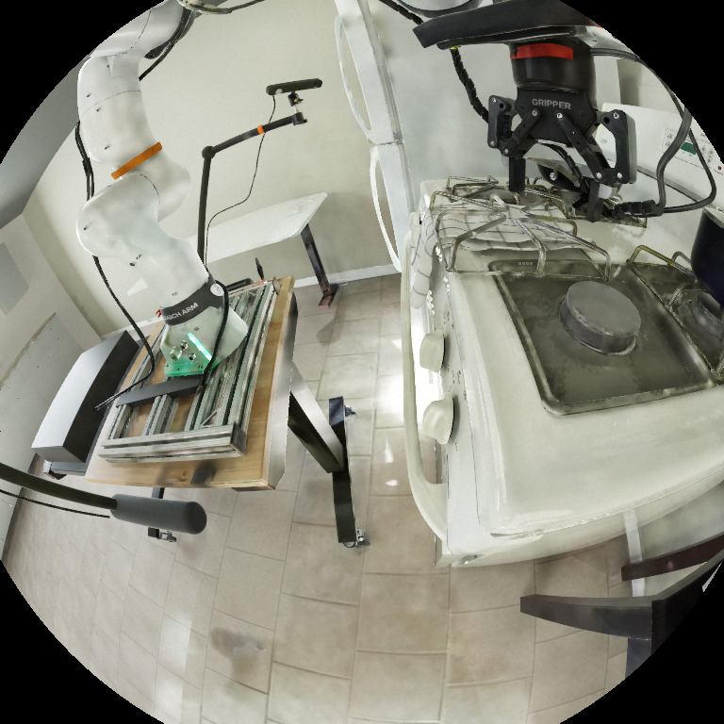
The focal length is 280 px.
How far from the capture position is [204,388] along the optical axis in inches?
19.50

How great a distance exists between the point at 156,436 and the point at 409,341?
1.611 feet

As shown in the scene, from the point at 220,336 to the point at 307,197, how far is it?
58.91 inches

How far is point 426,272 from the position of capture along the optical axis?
15.07 inches

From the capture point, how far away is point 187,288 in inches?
16.30

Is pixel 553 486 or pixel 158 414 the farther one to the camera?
pixel 158 414

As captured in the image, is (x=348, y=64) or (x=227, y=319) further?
(x=348, y=64)

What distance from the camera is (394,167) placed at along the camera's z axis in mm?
627

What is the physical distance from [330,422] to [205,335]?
2.429 ft

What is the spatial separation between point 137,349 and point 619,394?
1221mm

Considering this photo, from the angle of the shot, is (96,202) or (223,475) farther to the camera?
(223,475)

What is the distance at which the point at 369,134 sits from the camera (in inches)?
23.34

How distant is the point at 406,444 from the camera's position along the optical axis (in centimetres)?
31.4

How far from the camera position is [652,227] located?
0.32 m

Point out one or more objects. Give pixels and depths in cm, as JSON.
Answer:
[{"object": "burner cap", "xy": [591, 308], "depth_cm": 20.5}, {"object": "oven door", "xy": [432, 509], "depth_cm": 25.3}, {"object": "stove knob", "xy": [435, 340], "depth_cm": 29.6}, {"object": "grate", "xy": [452, 263], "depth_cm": 26.9}, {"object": "refrigerator", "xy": [377, 88], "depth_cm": 46.4}, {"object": "fridge door", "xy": [403, 207], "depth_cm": 71.2}]

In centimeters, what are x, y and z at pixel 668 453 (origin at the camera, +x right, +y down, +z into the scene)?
(20.3, 6.1, 10.0)

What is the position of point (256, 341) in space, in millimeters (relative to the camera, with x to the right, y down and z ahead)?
(-217, -42, 559)

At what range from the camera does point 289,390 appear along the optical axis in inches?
24.52
